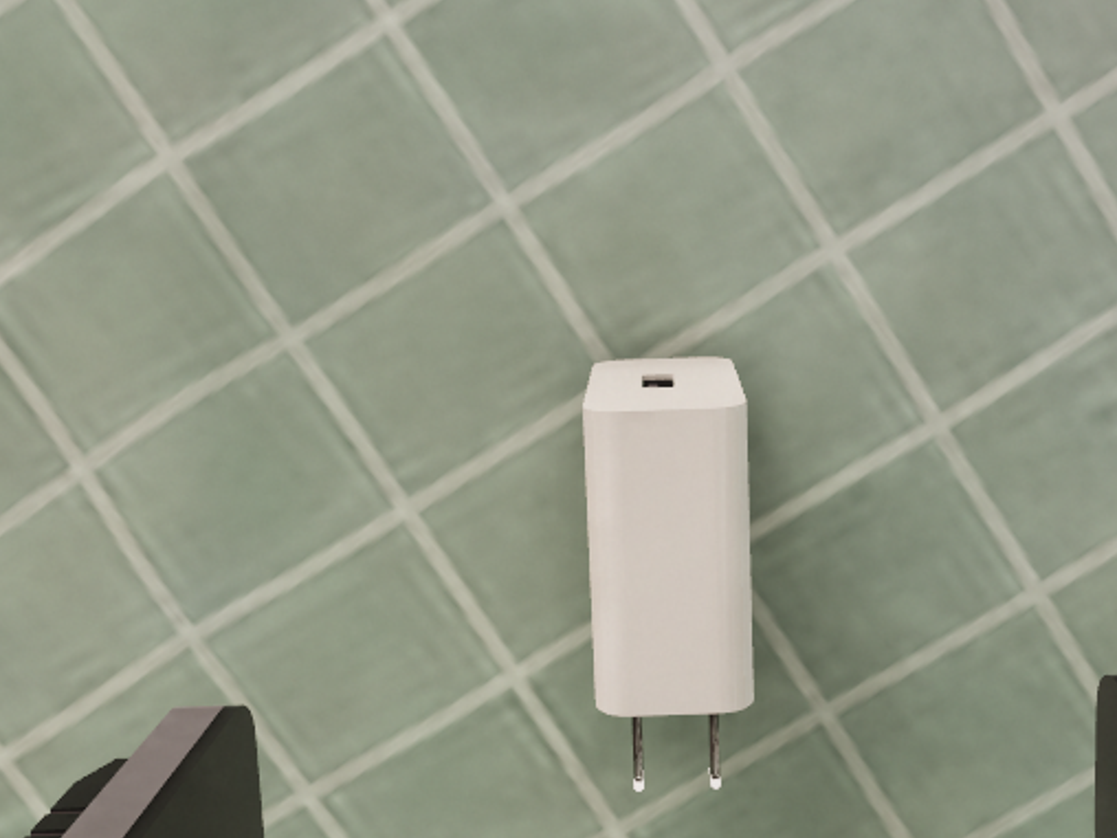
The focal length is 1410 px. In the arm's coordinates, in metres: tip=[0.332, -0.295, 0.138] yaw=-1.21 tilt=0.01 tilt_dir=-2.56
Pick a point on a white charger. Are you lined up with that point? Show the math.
White charger: at (689, 643)
Where the gripper would land: (668, 556)
Error right in the image ≈ 0.002 m
Error up in the image ≈ -0.014 m
Image right, in the arm's axes = (cos(yaw), sin(yaw)) = (cos(-1.21), sin(-1.21)) = (0.353, -0.936)
Image up, in the arm's axes = (-sin(yaw), cos(yaw)) = (0.936, 0.353)
Move = error right × image right + error up × image up = 0.002 × (0.353, -0.936) + (-0.014) × (0.936, 0.353) = (-0.012, -0.007) m
Target = tip + move = (0.332, -0.295) + (-0.012, -0.007) = (0.320, -0.302) m
Length of the move = √((-0.012)² + (-0.007)²) = 0.014 m
Lined up (within 0.02 m)? 0.014 < 0.02, so yes
